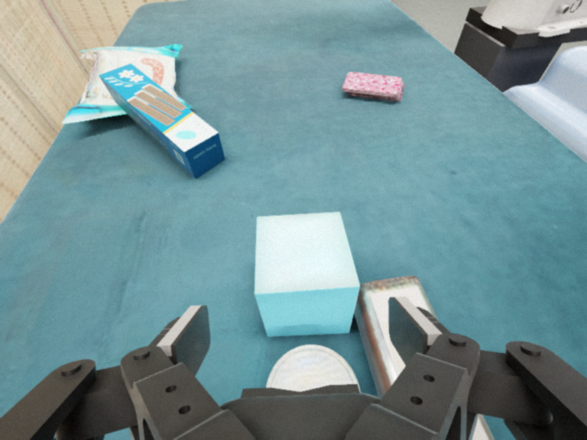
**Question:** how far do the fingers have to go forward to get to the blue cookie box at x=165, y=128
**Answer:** It's 8.7 inches.

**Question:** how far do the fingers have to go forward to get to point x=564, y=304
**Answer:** It's 4.1 inches.

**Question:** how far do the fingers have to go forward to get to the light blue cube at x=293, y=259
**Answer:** It's 2.5 inches.

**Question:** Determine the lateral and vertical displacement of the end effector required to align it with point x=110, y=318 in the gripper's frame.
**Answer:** Move the gripper 6.4 inches to the left and 2.1 inches down.

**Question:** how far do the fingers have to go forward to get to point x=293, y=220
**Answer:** It's 3.6 inches.

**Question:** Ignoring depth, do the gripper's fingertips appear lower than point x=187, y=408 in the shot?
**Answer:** No.

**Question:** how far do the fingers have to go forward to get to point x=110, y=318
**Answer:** It's 4.2 inches.

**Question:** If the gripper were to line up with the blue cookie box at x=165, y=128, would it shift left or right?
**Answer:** Left, that's it.

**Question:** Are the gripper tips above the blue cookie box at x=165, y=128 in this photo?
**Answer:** No.

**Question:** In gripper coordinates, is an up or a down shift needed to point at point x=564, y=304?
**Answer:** To aim directly at point x=564, y=304, the end effector must shift, in its own frame, down.

